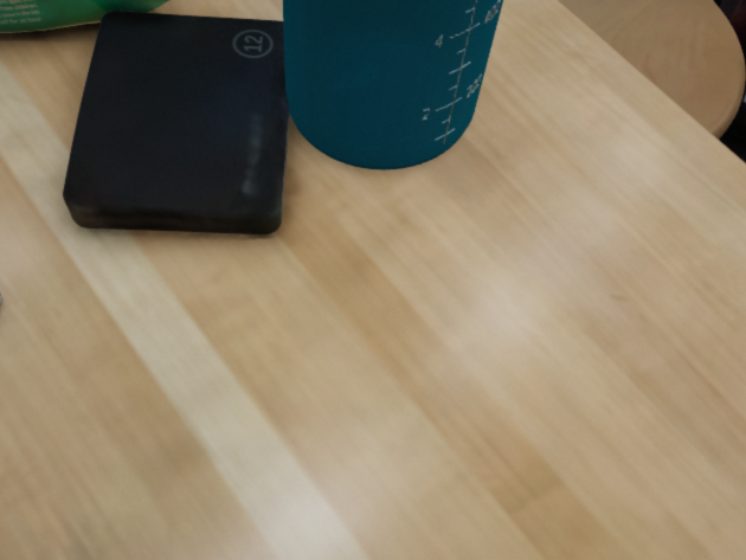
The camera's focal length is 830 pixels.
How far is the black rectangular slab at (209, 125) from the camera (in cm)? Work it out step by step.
Real size ~ 9.4 cm
Edge pixels: (77, 117), (288, 131)
Apparent size = sqrt((288 - 77)**2 + (131 - 117)**2) = 211 px
Distance from the camera = focal length * real size / apparent size = 830 * 9.4 / 211 = 37.0 cm
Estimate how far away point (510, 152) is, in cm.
39.8
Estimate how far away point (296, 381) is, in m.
0.34
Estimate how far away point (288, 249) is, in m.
0.37
